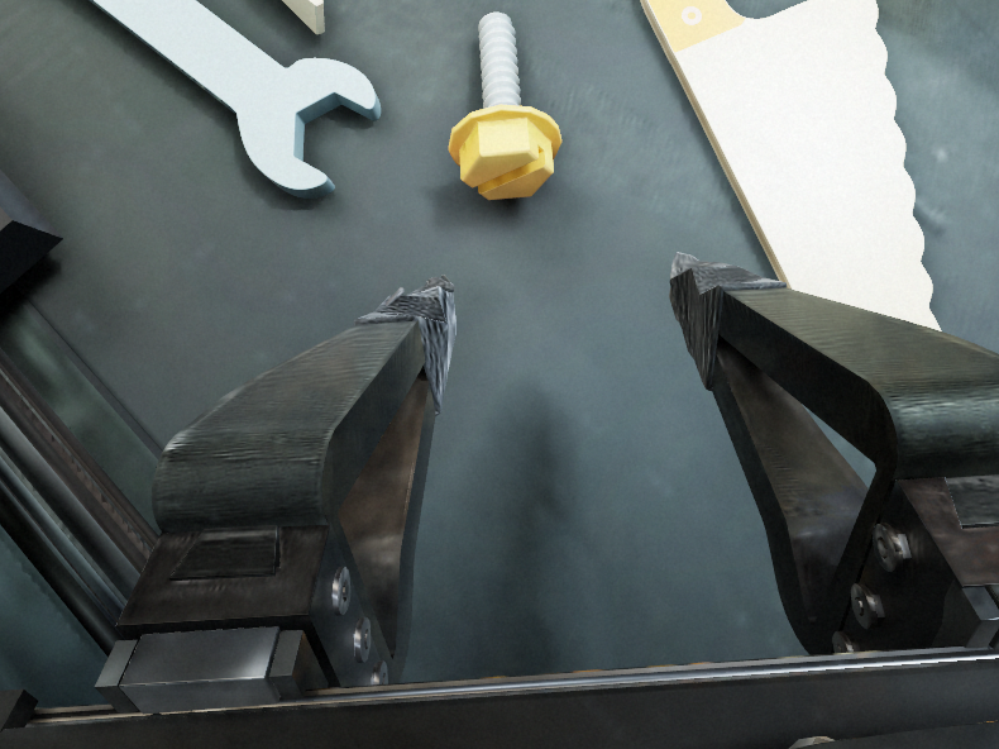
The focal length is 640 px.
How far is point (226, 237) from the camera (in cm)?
20.6
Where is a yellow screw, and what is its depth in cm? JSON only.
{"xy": [508, 134], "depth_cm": 18.0}
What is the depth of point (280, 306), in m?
0.203
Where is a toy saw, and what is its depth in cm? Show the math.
Position in the image: (793, 132)
Edges: (718, 160), (889, 84)
Size in pixels = √((889 - 718)² + (160 - 84)²) = 187 px
Real size ≈ 6.2 cm
Depth = focal length · real size / size in pixels = 640 · 6.2 / 187 = 21.2 cm
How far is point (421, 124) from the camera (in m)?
0.212
